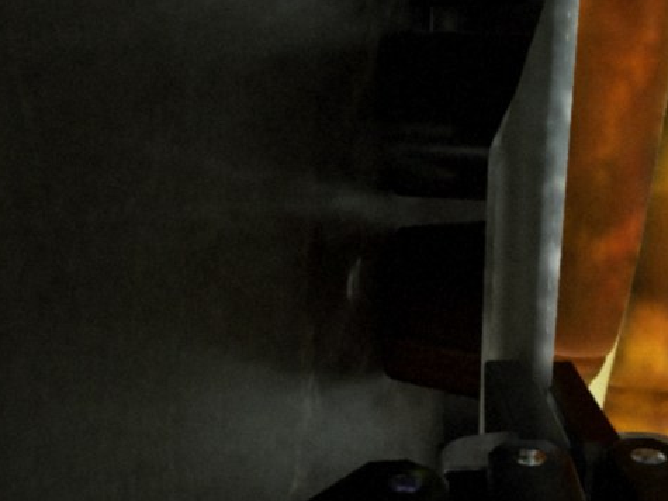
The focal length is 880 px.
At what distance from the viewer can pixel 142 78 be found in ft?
0.631

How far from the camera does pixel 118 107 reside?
183 mm

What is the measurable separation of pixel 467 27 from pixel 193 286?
0.406 m

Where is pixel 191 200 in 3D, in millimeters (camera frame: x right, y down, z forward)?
(-36, -13, 222)

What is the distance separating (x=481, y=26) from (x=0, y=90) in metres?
0.473

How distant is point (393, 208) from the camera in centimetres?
49.0

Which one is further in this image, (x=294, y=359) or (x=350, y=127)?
(x=350, y=127)

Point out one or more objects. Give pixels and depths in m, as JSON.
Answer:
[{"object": "white plate", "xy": [512, 289], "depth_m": 0.167}]

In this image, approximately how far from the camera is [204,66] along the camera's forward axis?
8.83 inches

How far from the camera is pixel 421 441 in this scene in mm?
672

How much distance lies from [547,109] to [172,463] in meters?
0.136

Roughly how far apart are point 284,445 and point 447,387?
0.583 ft

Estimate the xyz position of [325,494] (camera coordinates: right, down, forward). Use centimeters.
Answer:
(-0.1, 3.2, 11.5)

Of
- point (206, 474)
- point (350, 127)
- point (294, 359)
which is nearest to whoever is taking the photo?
point (206, 474)

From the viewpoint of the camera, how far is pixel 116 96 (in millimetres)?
182

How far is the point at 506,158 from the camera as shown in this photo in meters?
0.169

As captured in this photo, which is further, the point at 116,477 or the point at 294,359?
the point at 294,359

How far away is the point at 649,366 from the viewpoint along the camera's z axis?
181 mm
